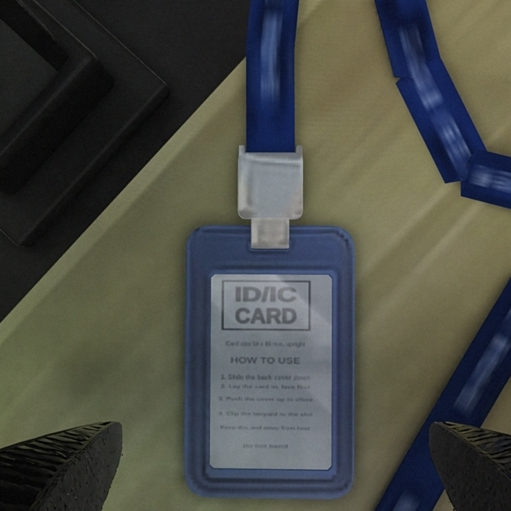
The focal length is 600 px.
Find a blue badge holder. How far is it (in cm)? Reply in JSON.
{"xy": [263, 305], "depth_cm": 24.3}
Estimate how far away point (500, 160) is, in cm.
24.0
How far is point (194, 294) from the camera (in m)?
0.243
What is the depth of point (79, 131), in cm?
67.4
